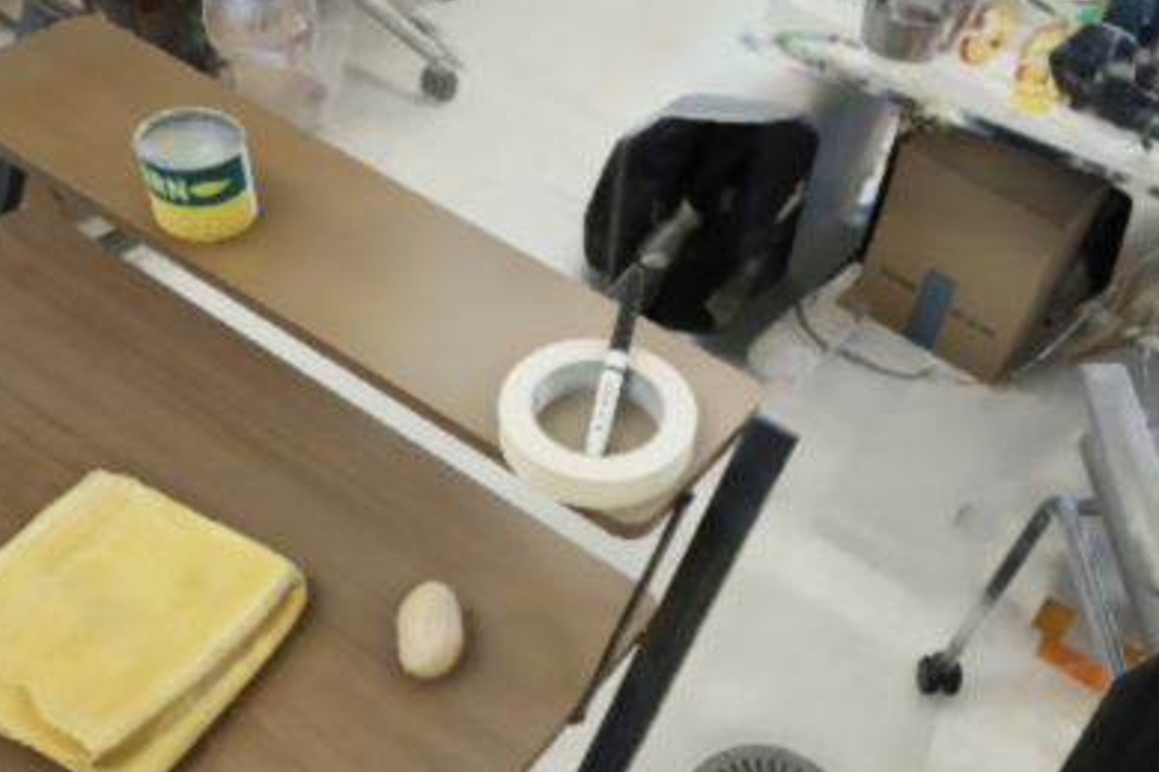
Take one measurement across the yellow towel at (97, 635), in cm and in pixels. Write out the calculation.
Real size ~ 17.2 cm
Edges: (37, 750), (169, 501)
Size in pixels = sqrt((169 - 37)**2 + (750 - 501)**2) = 282 px
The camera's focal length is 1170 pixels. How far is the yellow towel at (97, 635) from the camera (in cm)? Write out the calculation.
Depth = focal length * real size / size in pixels = 1170 * 17.2 / 282 = 71.4 cm
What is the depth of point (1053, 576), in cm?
174.9
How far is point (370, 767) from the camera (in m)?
0.682
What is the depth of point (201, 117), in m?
0.750
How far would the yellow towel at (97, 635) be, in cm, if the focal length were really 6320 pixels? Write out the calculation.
Depth = focal length * real size / size in pixels = 6320 * 17.2 / 282 = 385.5 cm
